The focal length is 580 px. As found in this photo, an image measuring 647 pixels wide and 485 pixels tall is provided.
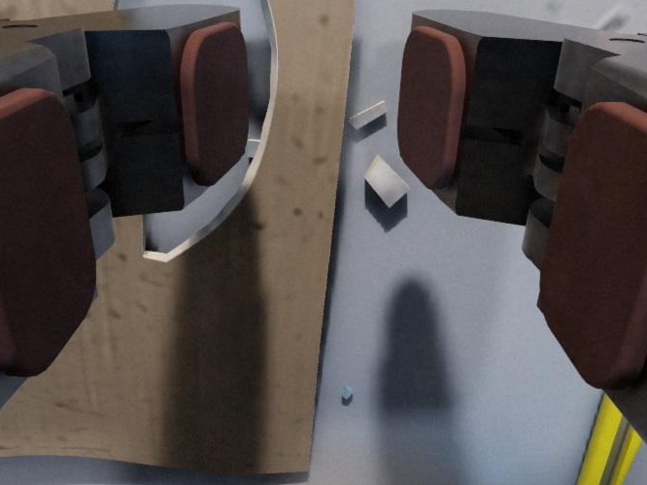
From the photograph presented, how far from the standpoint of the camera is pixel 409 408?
0.767 feet

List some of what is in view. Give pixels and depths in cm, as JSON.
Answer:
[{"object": "foam scrap", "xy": [365, 114], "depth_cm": 18.9}]

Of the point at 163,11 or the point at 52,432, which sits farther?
the point at 52,432

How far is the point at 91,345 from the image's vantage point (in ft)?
0.638

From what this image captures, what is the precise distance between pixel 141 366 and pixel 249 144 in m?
0.085

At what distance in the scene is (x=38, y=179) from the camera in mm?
63

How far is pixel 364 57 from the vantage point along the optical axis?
186mm

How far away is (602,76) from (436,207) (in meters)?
0.138

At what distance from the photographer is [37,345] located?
6.4 centimetres

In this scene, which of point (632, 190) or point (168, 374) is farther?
point (168, 374)

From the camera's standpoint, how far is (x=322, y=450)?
0.780 ft

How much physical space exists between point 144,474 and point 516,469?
155 mm

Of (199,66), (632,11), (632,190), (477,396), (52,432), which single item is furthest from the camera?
(477,396)

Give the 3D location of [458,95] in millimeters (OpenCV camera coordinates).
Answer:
(24, -26, 105)

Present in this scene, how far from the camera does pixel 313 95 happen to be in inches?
6.51

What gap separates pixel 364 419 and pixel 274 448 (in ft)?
0.123

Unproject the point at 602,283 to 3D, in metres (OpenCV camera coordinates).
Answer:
(0.030, 0.004, 0.063)

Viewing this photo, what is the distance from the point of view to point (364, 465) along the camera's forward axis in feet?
0.794
